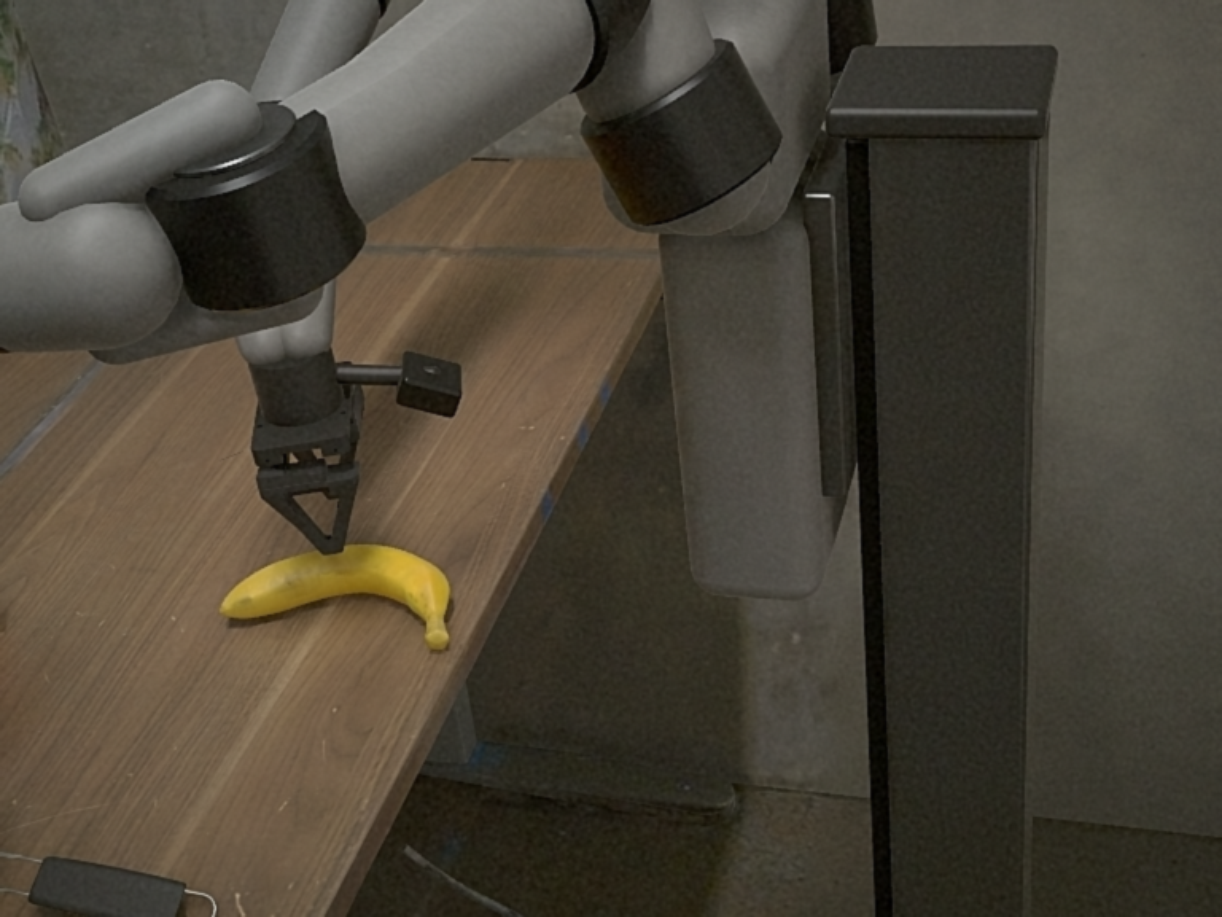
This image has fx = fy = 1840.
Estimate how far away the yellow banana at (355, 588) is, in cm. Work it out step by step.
Actual span ≈ 14.2 cm
Edges: (253, 573), (446, 603)
Span in the image = √((446 - 253)² + (603 - 573)²) = 195 px
Depth = focal length × actual span / span in the image = 1840 × 14.2 / 195 = 134.0 cm
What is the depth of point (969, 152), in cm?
107.5
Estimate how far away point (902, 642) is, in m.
1.283
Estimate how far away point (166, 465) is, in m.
1.517
